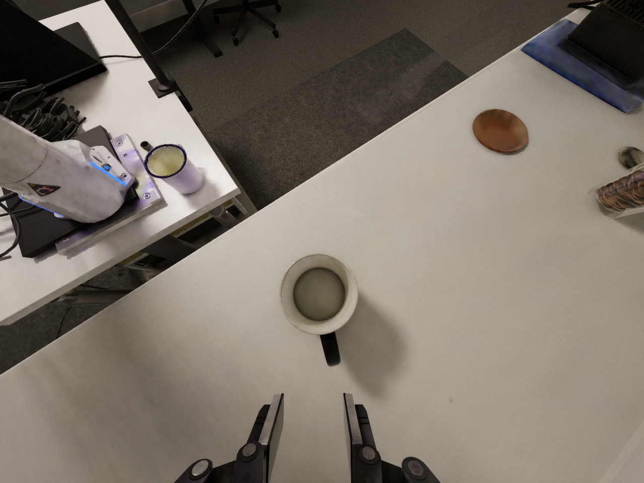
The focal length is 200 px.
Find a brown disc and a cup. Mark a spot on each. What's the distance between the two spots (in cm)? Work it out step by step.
Brown disc: at (507, 135), depth ≈ 38.9 cm
Cup: at (324, 298), depth ≈ 29.4 cm
Gap across the image ≈ 46.9 cm
Depth gap = 38.9 − 29.4 = 9.5 cm
Straight-line distance = √(gap across the image² + depth gap²) = √(46.9² + 9.5²) = 47.9 cm
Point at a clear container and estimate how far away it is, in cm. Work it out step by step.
Position in the image: (629, 193)
Opposite edges: (611, 177), (629, 214)
Size in pixels = √((629 − 611)² + (214 − 177)²) = 41 px
True size ≈ 6.8 cm
Depth = focal length × true size / size in pixels = 200 × 6.8 / 41 = 33.2 cm
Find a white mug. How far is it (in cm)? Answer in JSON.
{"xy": [168, 163], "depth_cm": 50.0}
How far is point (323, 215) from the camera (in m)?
0.345
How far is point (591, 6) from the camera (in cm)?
50.9
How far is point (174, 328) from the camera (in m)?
0.293
